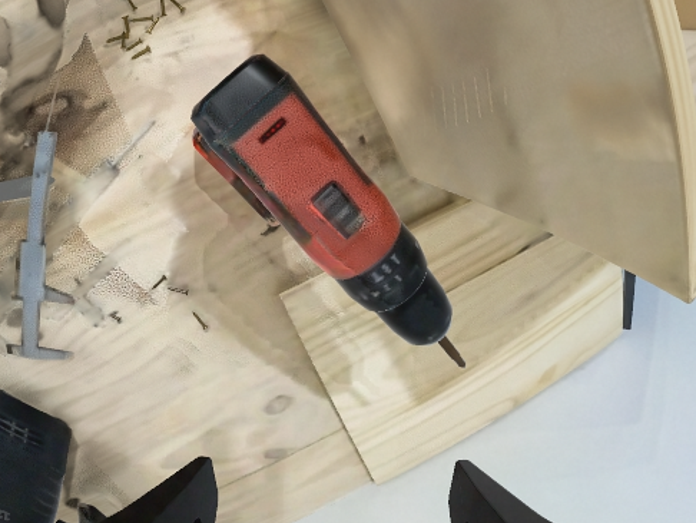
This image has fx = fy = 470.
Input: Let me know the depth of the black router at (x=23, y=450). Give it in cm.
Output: 35.9
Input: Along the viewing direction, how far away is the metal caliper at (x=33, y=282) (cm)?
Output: 38.5
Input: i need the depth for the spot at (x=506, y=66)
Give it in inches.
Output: 9.2
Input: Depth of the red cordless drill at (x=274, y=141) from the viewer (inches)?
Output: 8.0
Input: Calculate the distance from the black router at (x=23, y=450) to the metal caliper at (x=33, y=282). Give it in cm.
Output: 16.7
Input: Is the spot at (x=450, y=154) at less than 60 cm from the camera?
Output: yes
